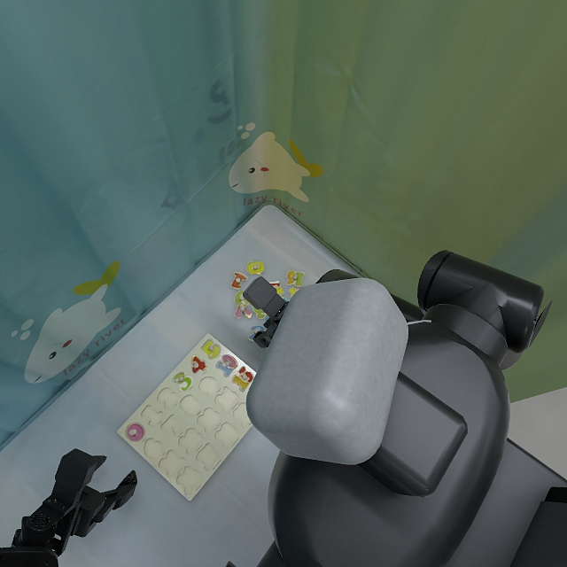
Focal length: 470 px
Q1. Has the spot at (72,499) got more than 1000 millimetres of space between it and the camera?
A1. no

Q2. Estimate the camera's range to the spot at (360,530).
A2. About 430 millimetres.

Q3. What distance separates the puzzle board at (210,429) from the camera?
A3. 1035 millimetres or so.

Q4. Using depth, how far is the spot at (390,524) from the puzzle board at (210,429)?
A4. Approximately 663 millimetres.

